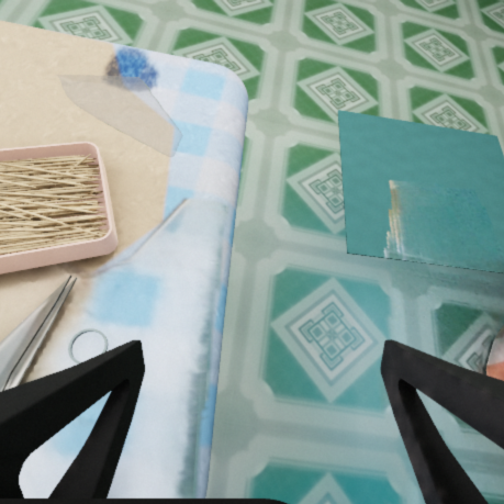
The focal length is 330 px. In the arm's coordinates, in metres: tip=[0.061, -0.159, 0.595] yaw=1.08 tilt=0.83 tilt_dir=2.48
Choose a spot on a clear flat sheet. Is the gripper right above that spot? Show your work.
Clear flat sheet: pixel (135, 103)
Where the gripper would land: (202, 406)
Gap right in the picture ≈ -0.085 m
Gap up in the picture ≈ 0.206 m
Picture right, in the arm's axes = (cos(yaw), sin(yaw)) = (cos(1.08), sin(1.08)) = (0.471, 0.882)
Picture up, in the arm's axes = (-sin(yaw), cos(yaw)) = (-0.882, 0.471)
Move = gap right × picture right + gap up × picture up = -0.085 × (0.471, 0.882) + 0.206 × (-0.882, 0.471) = (-0.222, 0.022) m
New position = tip + move = (0.061, -0.159) + (-0.222, 0.022) = (-0.161, -0.137) m
Length of the move = √((-0.222)² + 0.022²) = 0.223 m
Lined up (within 0.02 m)? 0.223 ≥ 0.02, so no
